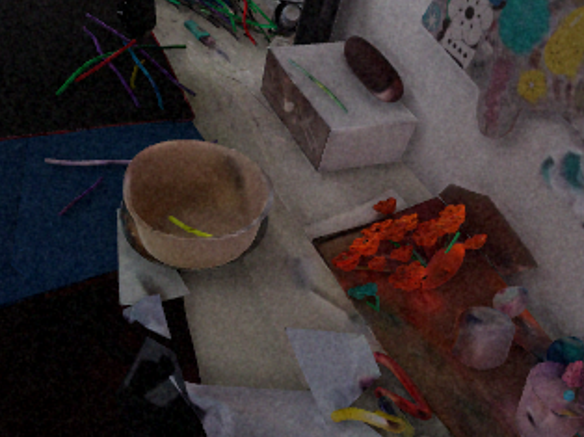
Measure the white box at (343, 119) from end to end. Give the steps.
Real size ≈ 27.1 cm
Edges: (275, 46), (383, 163)
Apparent size = √((383 − 275)² + (163 − 46)²) = 159 px
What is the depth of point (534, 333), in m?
0.698
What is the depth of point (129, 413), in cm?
51.9
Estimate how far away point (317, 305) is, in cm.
66.3
